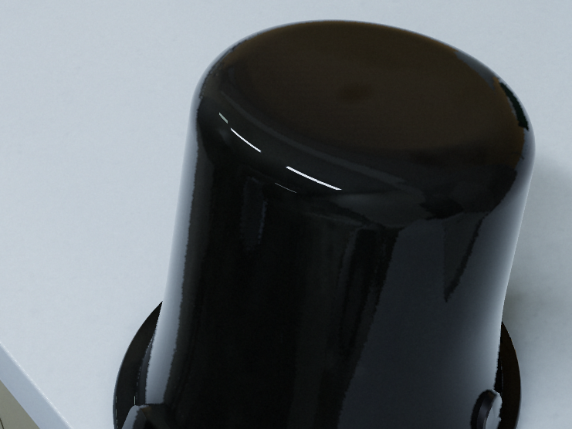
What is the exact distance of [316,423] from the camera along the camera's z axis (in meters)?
0.534

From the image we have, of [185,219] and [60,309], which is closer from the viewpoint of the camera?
[185,219]

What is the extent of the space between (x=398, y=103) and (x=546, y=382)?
0.158m

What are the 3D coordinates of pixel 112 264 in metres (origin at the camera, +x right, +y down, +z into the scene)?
(-0.082, 0.023, 0.673)

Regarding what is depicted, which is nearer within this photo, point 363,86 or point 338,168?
point 338,168

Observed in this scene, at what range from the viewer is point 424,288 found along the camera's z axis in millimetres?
506

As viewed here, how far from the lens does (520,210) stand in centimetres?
52.7

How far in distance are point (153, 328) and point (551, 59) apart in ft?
0.882

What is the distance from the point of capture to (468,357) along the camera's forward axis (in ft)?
1.787

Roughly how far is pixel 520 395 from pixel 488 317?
0.234ft

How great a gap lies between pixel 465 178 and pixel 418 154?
18 mm

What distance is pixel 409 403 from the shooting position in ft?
1.760

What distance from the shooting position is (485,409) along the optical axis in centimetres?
56.9

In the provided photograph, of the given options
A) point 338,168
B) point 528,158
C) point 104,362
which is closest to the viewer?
point 338,168

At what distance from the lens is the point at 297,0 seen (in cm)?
80.9

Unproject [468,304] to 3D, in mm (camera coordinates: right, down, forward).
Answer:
(67, 33, 524)

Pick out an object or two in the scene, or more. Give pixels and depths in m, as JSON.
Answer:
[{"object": "black bucket", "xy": [335, 415], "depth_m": 0.532}]

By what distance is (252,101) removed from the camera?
50.9 centimetres
